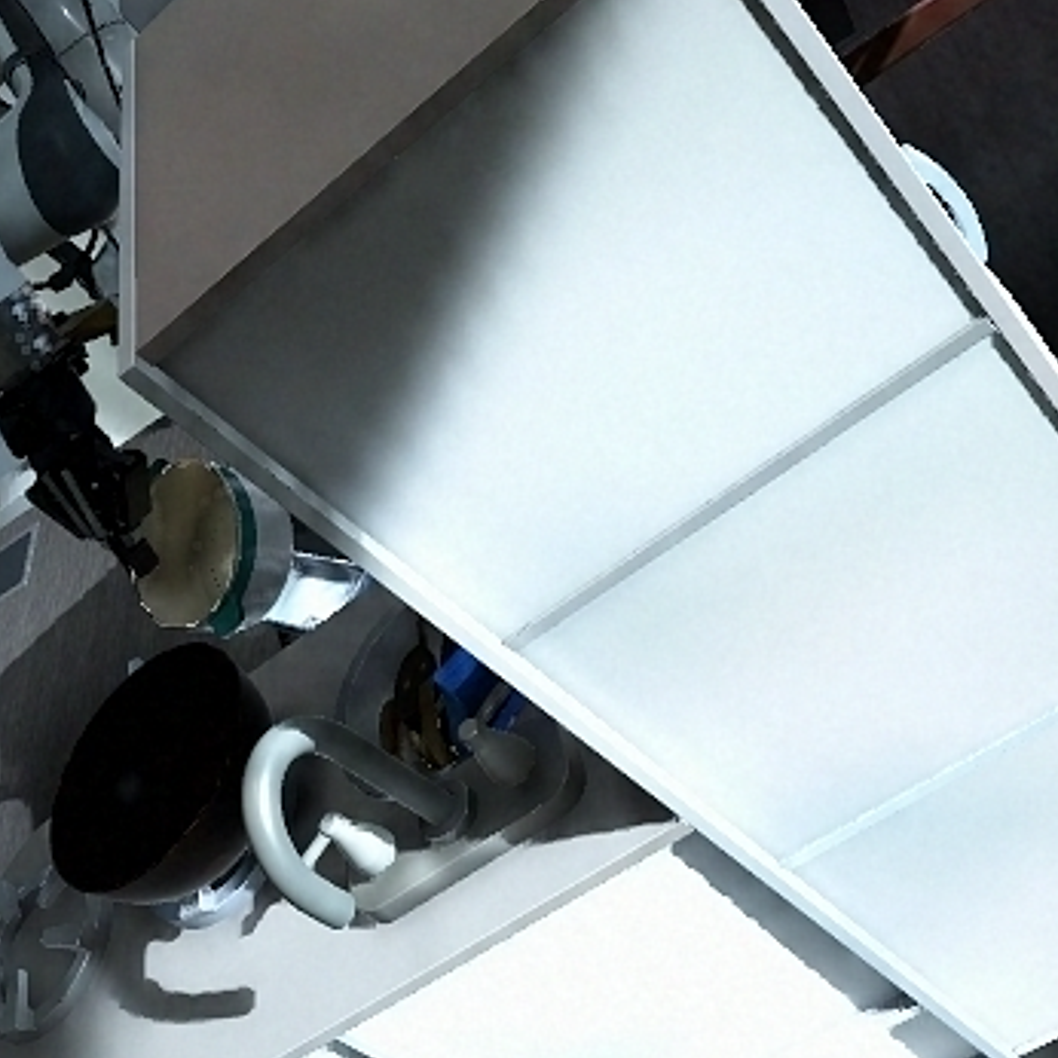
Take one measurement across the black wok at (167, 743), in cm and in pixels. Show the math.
True span ≈ 17.3 cm
Edge pixels: (133, 901), (190, 642)
Span in the image = √((190 − 133)² + (901 − 642)²) = 265 px
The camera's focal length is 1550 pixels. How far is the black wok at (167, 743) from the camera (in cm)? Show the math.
Distance from the camera = focal length × true span ÷ span in the image = 1550 × 17.3 ÷ 265 = 101.2 cm
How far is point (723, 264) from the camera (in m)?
0.567
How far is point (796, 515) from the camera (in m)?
0.654
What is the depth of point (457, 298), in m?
0.565
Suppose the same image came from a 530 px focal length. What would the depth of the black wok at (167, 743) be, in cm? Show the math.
Distance from the camera = focal length × true span ÷ span in the image = 530 × 17.3 ÷ 265 = 34.6 cm
